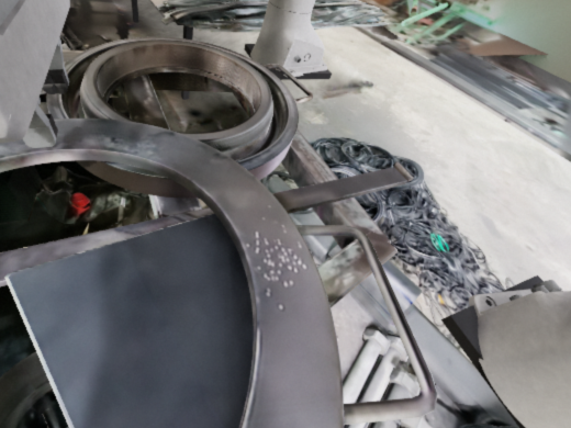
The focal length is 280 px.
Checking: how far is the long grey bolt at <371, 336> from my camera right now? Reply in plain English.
Looking through the camera, the long grey bolt at <371, 336> is about 108.1 centimetres away.
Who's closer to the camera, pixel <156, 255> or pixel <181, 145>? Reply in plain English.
Of pixel <156, 255> and pixel <181, 145>, the camera is closer to pixel <156, 255>.
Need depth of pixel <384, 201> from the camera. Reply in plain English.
Pixel <384, 201> is at a depth of 143.5 centimetres.
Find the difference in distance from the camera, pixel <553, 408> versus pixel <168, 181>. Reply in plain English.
From the camera, pixel <553, 408> is more distant than pixel <168, 181> by 8.9 centimetres.
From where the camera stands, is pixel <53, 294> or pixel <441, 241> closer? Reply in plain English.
Of the two, pixel <53, 294> and pixel <441, 241>, the one nearest the camera is pixel <53, 294>.
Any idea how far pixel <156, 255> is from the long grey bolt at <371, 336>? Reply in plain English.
The 3D distance between pixel <156, 255> and the long grey bolt at <371, 336> comes to 103.7 centimetres.
